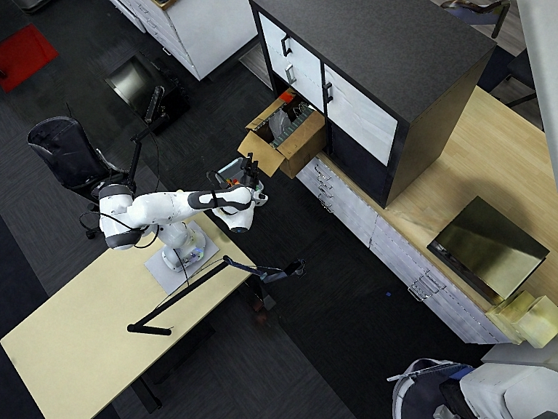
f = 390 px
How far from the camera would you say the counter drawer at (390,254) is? The camera is separated from the counter drawer at (390,254) by 2.21 meters.
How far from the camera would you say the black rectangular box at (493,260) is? The camera is separated from the black rectangular box at (493,260) by 1.57 meters.
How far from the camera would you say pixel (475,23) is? The camera is separated from pixel (475,23) by 2.44 meters.
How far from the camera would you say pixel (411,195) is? The camera is separated from pixel (411,195) by 1.88 meters.
